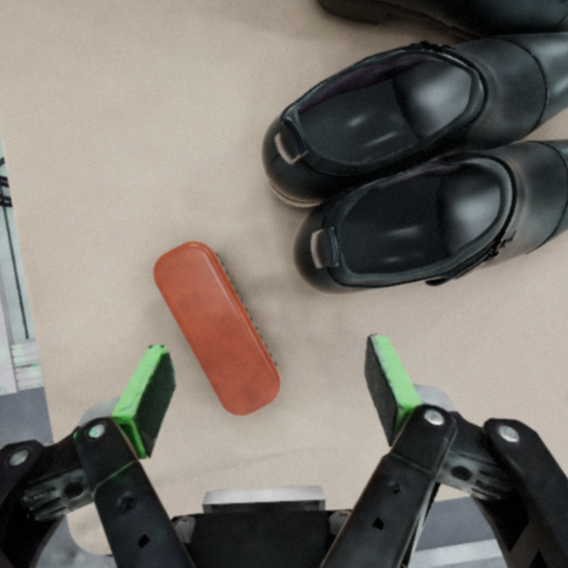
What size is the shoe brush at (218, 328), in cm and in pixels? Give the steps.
Physical size ≈ 13.7 cm
Opposite edges: (175, 247), (261, 408)
Size in pixels = √((261 - 175)² + (408 - 247)²) = 183 px
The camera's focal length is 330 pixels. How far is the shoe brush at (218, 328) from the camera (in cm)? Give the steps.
Depth = focal length × physical size / size in pixels = 330 × 13.7 / 183 = 24.7 cm
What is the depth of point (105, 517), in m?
0.073
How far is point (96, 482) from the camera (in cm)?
8.4
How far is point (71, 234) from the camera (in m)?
0.287
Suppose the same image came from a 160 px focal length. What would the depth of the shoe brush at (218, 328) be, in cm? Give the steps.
Depth = focal length × physical size / size in pixels = 160 × 13.7 / 183 = 12.0 cm
